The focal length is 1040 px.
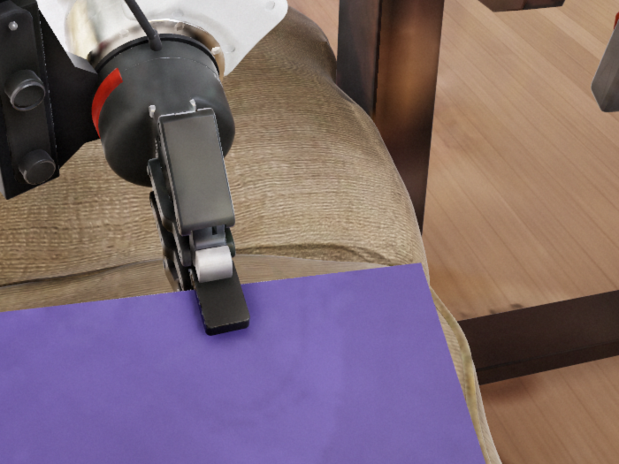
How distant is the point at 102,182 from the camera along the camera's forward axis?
779 millimetres

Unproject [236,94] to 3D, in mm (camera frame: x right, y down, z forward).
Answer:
(-62, -117, 878)

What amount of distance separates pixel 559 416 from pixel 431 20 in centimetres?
60.1

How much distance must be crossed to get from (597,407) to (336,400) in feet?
2.922

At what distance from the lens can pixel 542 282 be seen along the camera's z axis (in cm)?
152.5

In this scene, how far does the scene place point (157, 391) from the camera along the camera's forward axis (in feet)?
1.569

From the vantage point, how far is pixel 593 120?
199.9 centimetres

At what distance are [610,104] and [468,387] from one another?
0.825 feet

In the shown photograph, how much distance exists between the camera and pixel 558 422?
1.268 meters

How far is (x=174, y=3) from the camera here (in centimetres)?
56.9

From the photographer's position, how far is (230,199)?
0.505 meters

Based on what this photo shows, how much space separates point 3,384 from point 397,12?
20.40 inches

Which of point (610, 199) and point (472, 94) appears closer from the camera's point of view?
point (610, 199)

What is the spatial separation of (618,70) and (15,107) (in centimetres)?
39.2

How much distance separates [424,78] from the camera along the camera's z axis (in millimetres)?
914

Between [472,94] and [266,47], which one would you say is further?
[472,94]

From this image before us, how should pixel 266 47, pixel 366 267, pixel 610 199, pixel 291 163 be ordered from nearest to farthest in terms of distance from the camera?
pixel 366 267, pixel 291 163, pixel 266 47, pixel 610 199

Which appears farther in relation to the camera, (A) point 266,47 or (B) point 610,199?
(B) point 610,199

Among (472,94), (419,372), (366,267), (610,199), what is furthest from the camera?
(472,94)

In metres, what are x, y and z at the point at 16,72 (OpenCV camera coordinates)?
(-0.154, -0.084, 0.544)

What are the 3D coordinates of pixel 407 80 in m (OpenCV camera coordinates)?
(0.086, -0.133, 0.909)

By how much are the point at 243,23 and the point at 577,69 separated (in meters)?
1.745

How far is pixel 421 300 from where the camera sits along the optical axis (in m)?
0.523
